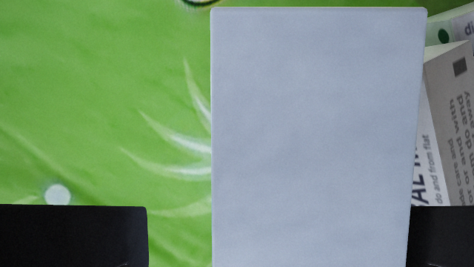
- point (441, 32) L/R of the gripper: right
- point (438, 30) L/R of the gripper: right
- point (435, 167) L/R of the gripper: right
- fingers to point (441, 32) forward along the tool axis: 4.4 cm
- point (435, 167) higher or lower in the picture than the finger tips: higher
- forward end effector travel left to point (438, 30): 4.5 cm
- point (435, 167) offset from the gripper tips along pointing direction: 2.2 cm
